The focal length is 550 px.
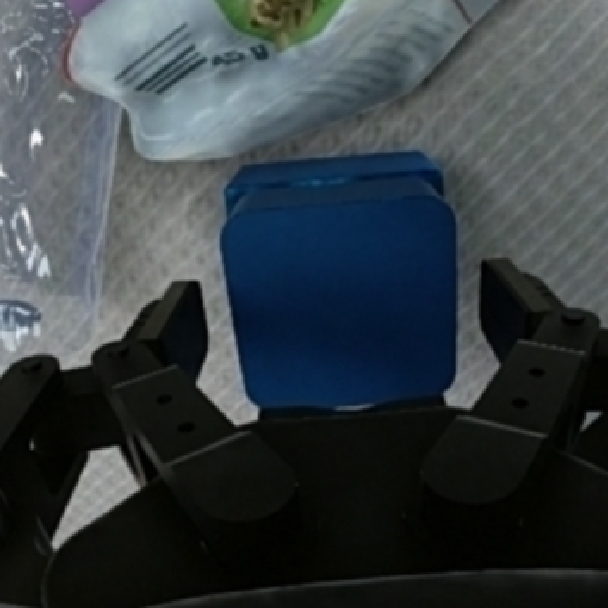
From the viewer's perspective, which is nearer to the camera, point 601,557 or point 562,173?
point 601,557

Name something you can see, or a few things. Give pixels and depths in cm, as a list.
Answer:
- blue block (324, 307): 14.6 cm

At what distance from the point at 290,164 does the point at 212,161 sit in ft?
0.096

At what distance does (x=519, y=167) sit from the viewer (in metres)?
0.187

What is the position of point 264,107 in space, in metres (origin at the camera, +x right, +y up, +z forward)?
(-0.012, 0.056, 0.152)

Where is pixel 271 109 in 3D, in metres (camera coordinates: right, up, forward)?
(-0.010, 0.056, 0.154)

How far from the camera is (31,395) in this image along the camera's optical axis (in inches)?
3.77

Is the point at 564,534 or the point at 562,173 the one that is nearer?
the point at 564,534

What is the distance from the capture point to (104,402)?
107 mm

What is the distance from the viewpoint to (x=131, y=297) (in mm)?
212

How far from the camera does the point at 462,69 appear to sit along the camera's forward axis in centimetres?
17.3

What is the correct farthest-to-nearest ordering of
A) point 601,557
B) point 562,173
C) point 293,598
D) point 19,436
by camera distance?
point 562,173
point 19,436
point 601,557
point 293,598

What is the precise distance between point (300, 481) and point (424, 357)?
8.6 cm

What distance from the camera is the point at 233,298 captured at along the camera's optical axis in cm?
14.6

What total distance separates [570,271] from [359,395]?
0.353ft

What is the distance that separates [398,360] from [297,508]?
9.5 cm

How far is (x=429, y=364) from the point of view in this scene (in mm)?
153

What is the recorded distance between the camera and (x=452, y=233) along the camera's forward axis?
0.137m
